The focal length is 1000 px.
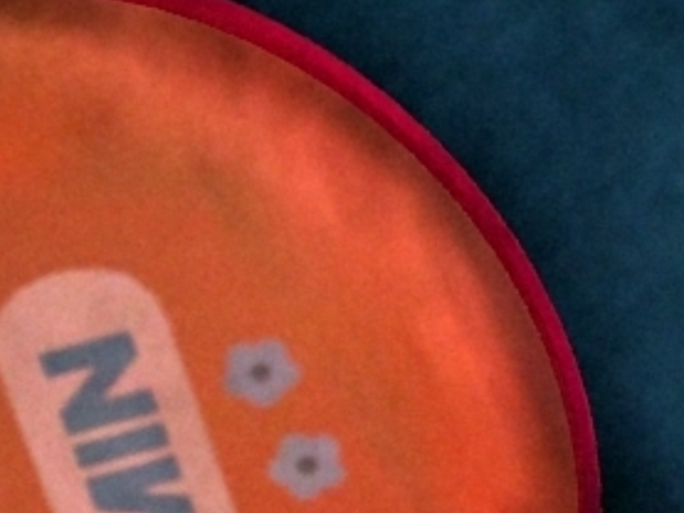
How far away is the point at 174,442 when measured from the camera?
111mm

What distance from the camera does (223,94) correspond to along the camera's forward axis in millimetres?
110

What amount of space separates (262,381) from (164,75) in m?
0.033

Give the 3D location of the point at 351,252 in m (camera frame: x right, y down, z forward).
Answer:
(0.001, 0.000, 0.108)

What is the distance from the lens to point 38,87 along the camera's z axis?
113mm

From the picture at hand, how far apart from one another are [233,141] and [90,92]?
15mm

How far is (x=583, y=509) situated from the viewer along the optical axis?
4.01 inches

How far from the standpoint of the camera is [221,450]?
0.110 meters

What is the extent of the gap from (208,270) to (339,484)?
27mm

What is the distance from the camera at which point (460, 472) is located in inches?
4.17

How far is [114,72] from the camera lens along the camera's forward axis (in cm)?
11.2

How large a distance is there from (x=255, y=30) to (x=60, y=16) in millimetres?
20

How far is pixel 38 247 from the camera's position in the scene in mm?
114

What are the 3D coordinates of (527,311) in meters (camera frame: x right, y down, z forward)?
(0.020, 0.006, 0.105)

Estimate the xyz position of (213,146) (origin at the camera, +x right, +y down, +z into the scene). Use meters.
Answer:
(-0.013, -0.011, 0.110)

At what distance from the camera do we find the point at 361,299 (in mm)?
108
